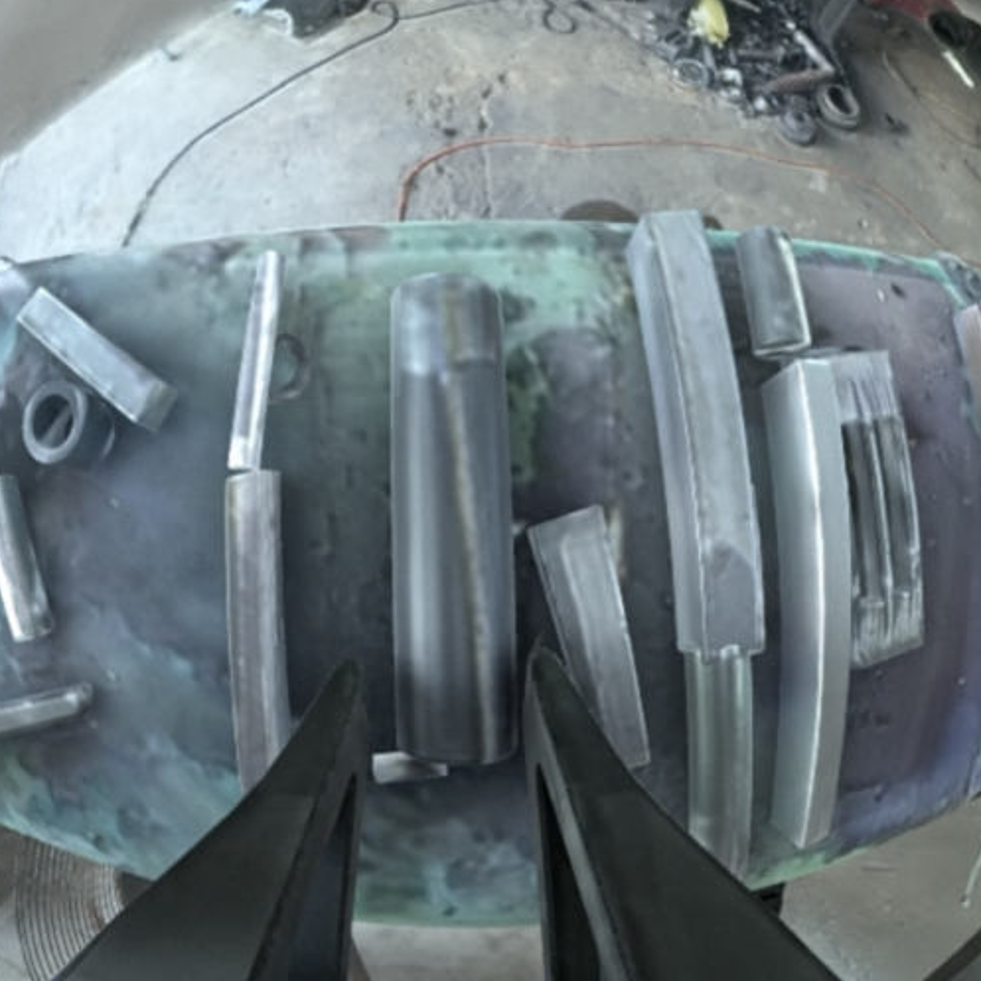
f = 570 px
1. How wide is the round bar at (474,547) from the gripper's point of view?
21 mm
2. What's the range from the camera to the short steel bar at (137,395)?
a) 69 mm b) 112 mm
b) 112 mm
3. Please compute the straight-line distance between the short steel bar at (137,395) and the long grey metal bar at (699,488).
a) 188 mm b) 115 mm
b) 115 mm
